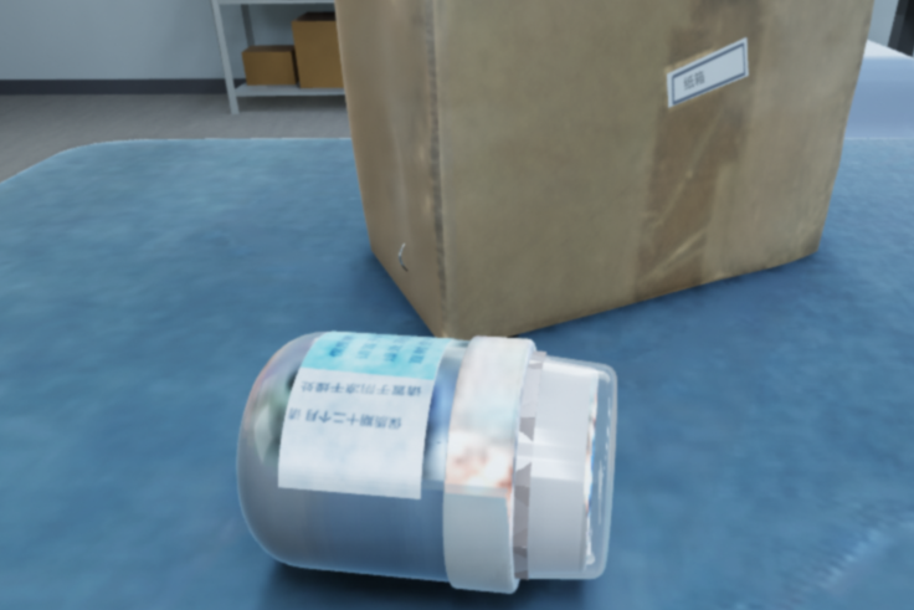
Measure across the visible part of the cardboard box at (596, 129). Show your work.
Physical size ≈ 24.3 cm
Edges: (350, 134), (846, 125)
Apparent size = √((846 − 350)² + (134 − 125)²) = 496 px
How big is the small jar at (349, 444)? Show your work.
Physical size ≈ 6.2 cm
Edges: (338, 571), (359, 333)
Apparent size = √((359 − 338)² + (571 − 333)²) = 239 px
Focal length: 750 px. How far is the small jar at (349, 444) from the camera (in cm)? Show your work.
Depth = focal length × physical size ÷ apparent size = 750 × 6.2 ÷ 239 = 19.5 cm
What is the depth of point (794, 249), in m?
0.40
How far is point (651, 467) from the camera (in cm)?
26.2
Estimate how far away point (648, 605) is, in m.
0.21
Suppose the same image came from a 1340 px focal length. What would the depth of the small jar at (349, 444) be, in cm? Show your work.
Depth = focal length × physical size ÷ apparent size = 1340 × 6.2 ÷ 239 = 34.8 cm
